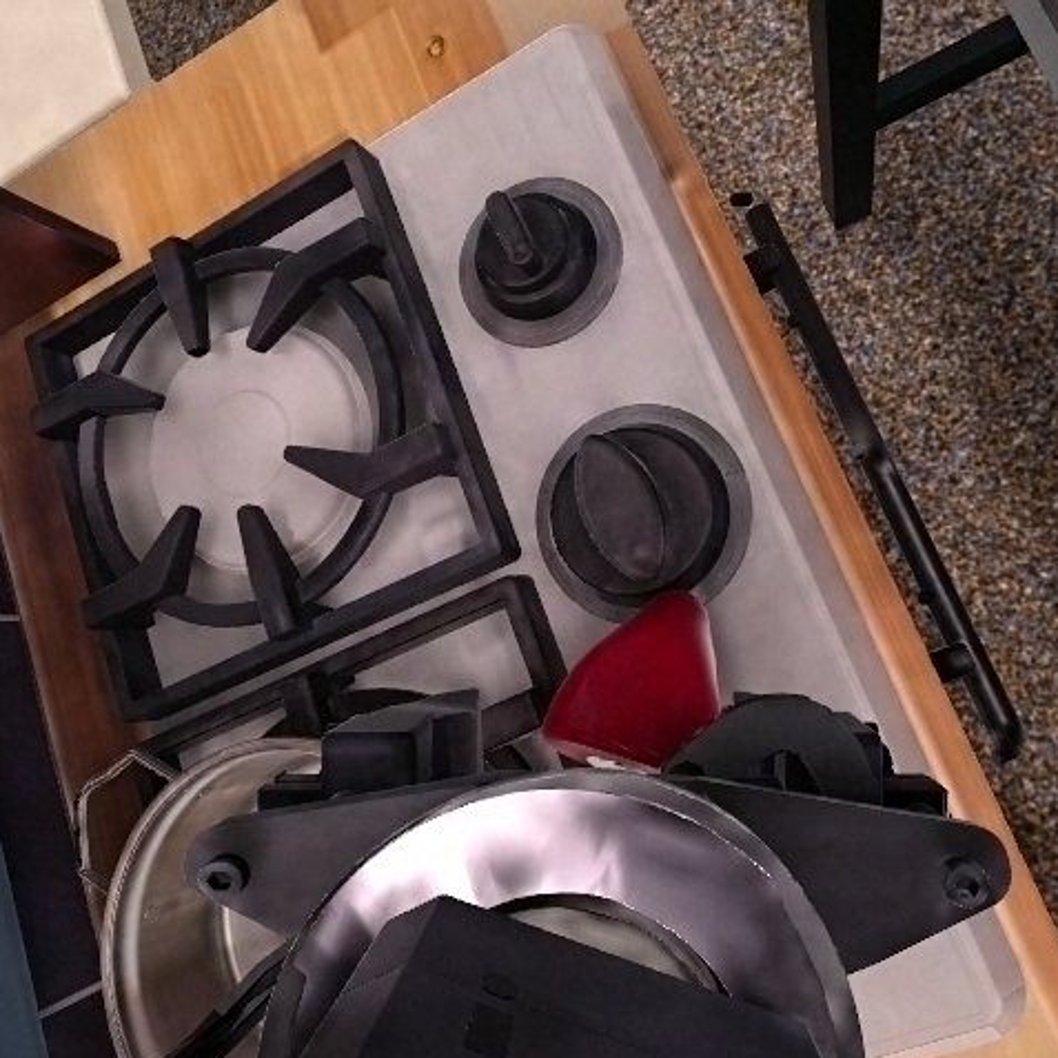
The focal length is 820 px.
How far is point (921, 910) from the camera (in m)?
0.102
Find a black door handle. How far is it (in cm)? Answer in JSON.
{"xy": [908, 529], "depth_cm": 26.1}
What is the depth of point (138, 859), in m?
0.193
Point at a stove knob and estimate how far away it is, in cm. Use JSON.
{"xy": [560, 242], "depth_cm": 21.5}
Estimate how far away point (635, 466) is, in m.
0.197
